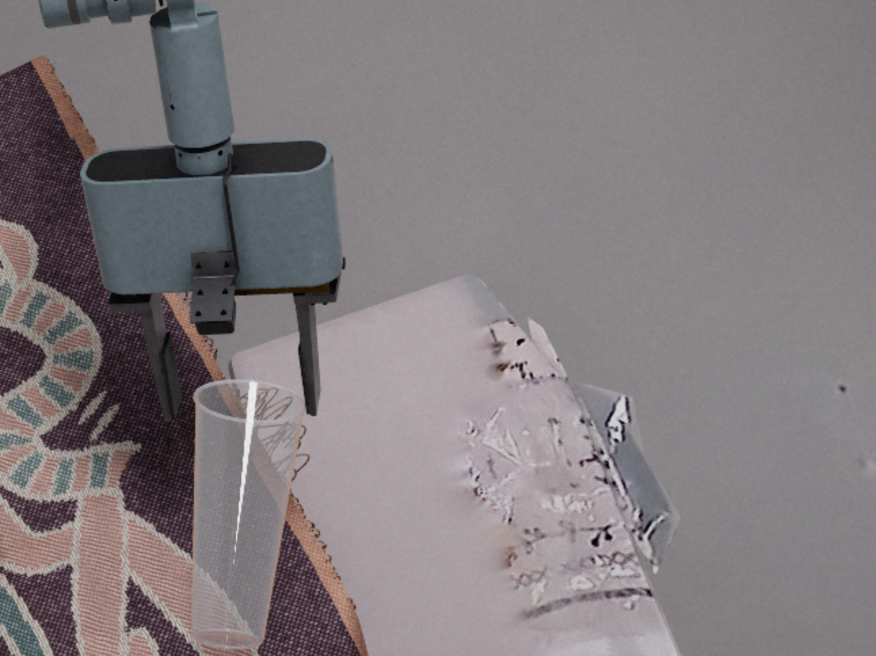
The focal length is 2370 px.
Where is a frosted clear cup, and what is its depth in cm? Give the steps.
Position in the image: (255, 426)
Opposite edges: (247, 649), (249, 379)
Size in the image = sqrt((249 - 247)^2 + (649 - 379)^2) = 270 px
Real size: about 18.1 cm
Depth = focal length * real size / size in the image = 2370 * 18.1 / 270 = 158.9 cm
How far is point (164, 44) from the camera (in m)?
1.428
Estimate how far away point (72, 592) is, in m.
1.639
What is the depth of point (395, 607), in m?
1.902
